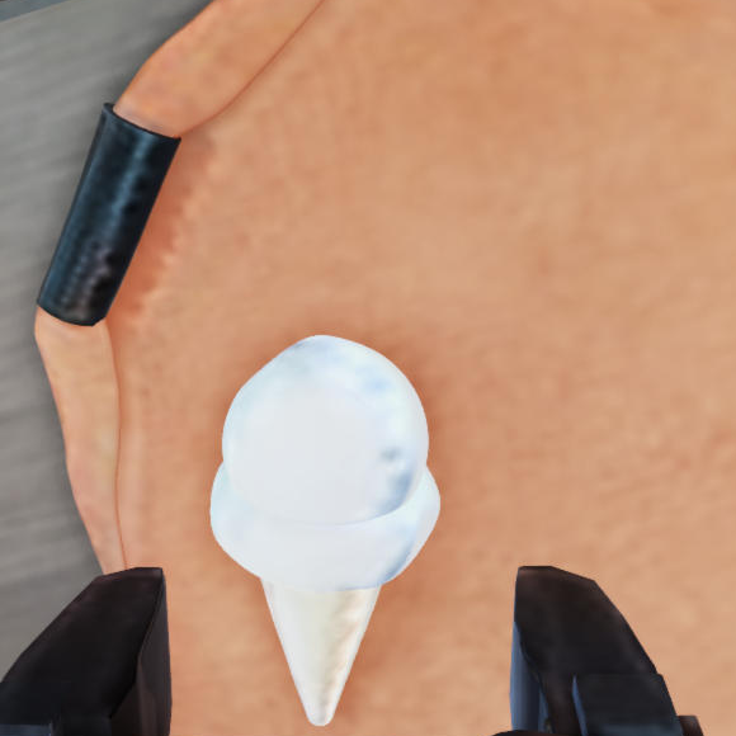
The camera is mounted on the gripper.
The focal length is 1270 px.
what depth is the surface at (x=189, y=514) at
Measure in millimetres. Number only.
265
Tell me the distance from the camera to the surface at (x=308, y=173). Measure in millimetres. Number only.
243
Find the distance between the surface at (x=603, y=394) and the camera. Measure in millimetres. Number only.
256
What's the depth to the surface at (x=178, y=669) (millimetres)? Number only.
276
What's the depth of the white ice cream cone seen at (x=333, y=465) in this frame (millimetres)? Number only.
217
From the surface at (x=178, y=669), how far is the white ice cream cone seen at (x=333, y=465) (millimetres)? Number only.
84
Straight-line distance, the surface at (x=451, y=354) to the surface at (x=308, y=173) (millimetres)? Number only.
45
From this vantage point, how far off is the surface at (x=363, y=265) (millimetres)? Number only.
248
